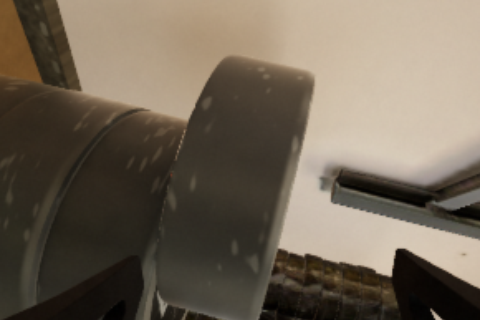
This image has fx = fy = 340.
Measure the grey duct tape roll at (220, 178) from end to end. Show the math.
Real size ≈ 12.5 cm
Opposite edges: (199, 313), (262, 59)
Size in the image = √((262 - 199)² + (313 - 59)²) = 262 px
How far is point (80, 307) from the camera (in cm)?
8.3
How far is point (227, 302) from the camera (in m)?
0.149
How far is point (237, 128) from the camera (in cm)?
14.0
